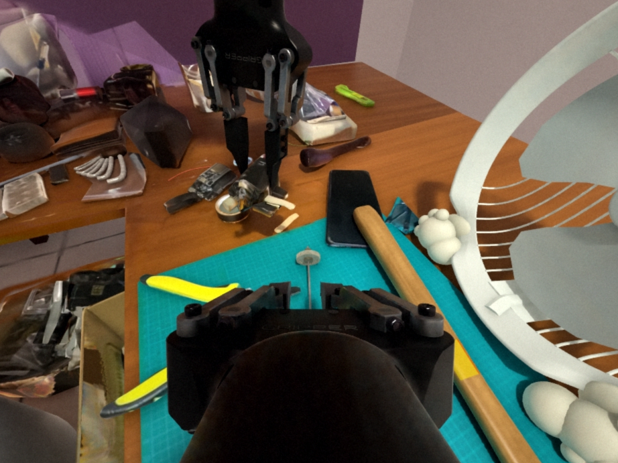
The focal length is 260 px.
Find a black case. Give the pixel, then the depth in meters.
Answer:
[159, 121], 0.397 meters

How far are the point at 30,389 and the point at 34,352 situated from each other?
71 mm

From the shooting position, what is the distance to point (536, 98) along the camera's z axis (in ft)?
0.756

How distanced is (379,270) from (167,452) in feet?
0.780

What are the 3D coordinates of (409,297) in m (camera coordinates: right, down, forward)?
(0.092, 0.061, 0.237)

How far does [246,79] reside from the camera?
0.202 meters

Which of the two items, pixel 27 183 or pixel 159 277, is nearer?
pixel 159 277

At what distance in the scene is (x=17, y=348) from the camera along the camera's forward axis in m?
0.525

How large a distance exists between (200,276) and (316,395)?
26.8 cm

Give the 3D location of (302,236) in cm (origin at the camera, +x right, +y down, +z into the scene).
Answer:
(-0.9, 0.7, 31.7)

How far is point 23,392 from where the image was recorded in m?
0.492

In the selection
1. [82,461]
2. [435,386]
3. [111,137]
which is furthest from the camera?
[111,137]

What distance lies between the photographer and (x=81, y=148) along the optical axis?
0.444m

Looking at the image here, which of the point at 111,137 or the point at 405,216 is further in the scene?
the point at 111,137

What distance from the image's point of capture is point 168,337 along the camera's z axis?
7.9 centimetres

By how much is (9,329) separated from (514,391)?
0.902 meters

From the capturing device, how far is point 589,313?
0.638 feet

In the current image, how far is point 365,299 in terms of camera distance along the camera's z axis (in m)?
0.101
